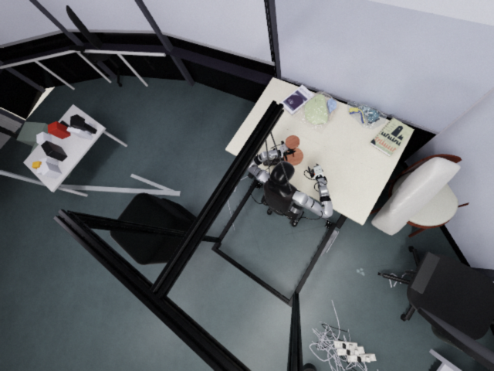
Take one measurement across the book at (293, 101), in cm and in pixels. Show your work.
Physical size ≈ 24.9 cm
Endpoints: (286, 109), (306, 88)
Size in the image = √((306 - 286)² + (109 - 88)²) = 29 px
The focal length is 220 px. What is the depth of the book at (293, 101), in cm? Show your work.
Distance from the camera = focal length · physical size / size in the image = 220 · 24.9 / 29 = 188.9 cm
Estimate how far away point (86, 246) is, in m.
0.719
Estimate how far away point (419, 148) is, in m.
1.972
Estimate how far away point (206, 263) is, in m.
2.451
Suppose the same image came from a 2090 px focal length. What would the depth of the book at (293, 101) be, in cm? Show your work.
Distance from the camera = focal length · physical size / size in the image = 2090 · 24.9 / 29 = 1794.5 cm
